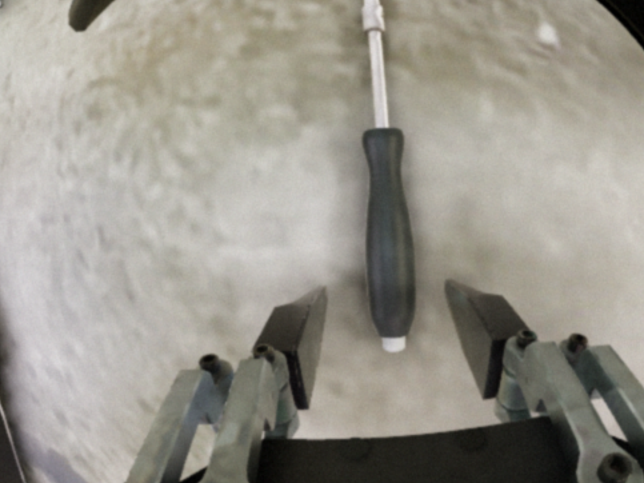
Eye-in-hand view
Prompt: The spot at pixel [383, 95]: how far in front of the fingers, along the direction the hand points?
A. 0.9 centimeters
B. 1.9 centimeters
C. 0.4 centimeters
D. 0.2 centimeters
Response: B

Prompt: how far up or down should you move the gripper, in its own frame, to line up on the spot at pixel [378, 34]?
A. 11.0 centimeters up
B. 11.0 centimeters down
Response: A

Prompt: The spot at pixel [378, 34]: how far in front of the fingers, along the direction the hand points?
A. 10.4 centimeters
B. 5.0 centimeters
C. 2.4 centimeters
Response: C

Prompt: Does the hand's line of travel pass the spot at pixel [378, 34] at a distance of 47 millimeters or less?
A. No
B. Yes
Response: A

